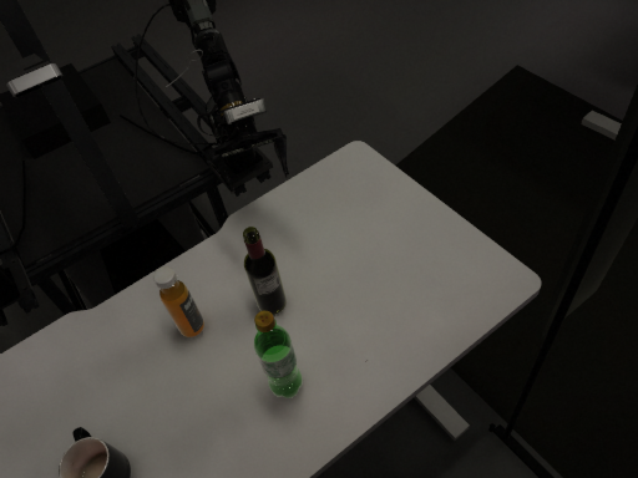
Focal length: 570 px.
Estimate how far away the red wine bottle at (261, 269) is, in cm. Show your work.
Real span ≈ 6.0 cm
Opposite edges: (246, 275), (277, 265)
Span in pixels = sqrt((277 - 246)^2 + (275 - 265)^2) = 33 px
Depth = focal length * real span / span in pixels = 570 * 6.0 / 33 = 103.6 cm
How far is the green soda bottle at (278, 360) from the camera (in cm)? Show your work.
Real span ≈ 5.8 cm
Opposite edges: (261, 366), (295, 355)
Span in pixels = sqrt((295 - 261)^2 + (366 - 355)^2) = 36 px
Depth = focal length * real span / span in pixels = 570 * 5.8 / 36 = 91.8 cm
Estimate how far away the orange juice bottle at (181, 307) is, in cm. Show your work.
Real span ≈ 5.0 cm
Opposite edges: (169, 313), (194, 301)
Span in pixels = sqrt((194 - 169)^2 + (313 - 301)^2) = 28 px
Depth = focal length * real span / span in pixels = 570 * 5.0 / 28 = 101.8 cm
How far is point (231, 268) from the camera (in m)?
1.247
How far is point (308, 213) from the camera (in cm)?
132.4
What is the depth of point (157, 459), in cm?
100.1
